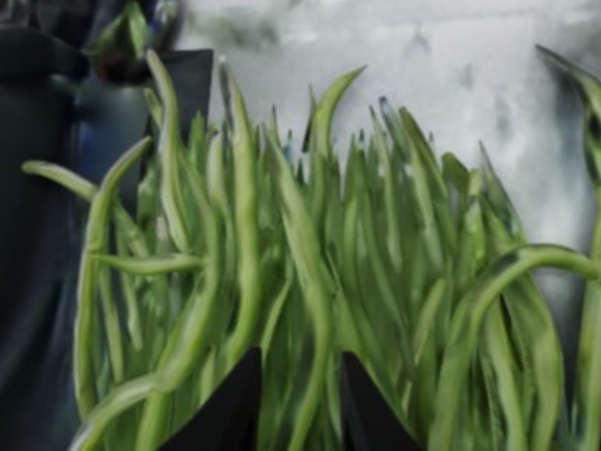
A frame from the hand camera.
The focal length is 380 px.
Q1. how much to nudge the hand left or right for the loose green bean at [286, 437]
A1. 0.5 cm to the left.

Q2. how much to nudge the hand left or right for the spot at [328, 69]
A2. 1.0 cm to the right.

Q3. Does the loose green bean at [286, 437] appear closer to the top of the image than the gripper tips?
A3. No.

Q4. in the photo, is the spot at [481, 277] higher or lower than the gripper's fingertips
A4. Higher.

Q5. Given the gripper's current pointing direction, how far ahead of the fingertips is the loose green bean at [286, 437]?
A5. 0.7 cm.

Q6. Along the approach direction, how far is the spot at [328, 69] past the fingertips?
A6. 12.8 cm.

